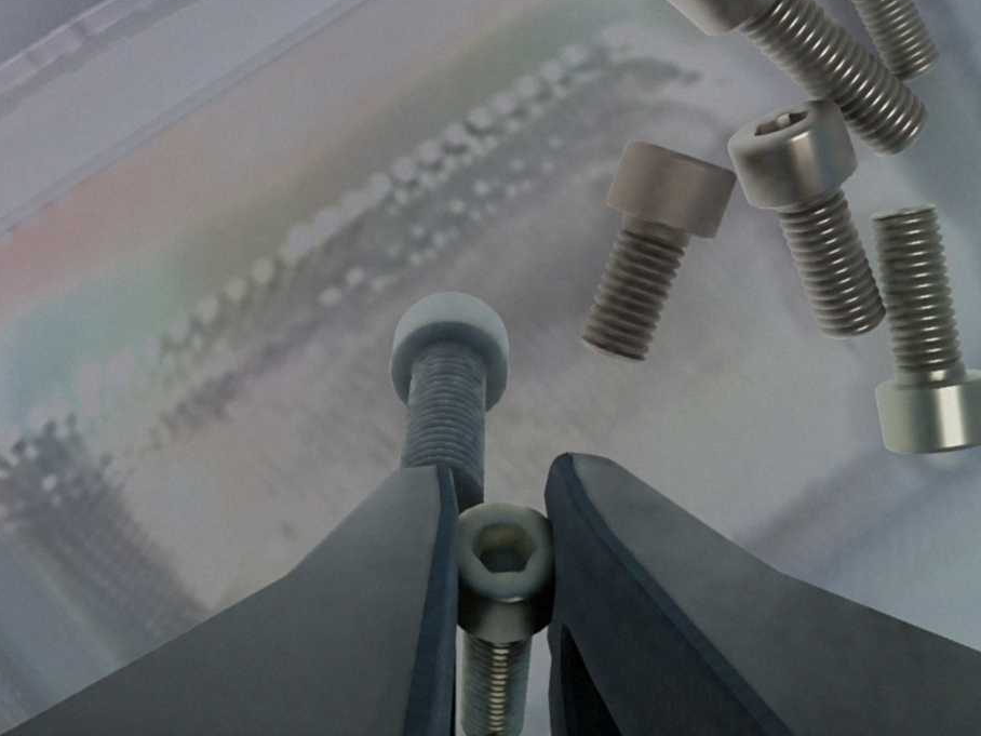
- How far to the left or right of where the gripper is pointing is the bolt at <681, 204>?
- 0.021 metres right.
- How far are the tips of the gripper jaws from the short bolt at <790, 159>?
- I'd put it at 0.058 metres.
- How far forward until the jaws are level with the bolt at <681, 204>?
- Approx. 0.038 metres.
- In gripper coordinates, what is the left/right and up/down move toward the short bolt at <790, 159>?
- You'd move 0.034 metres right and 0.018 metres up.
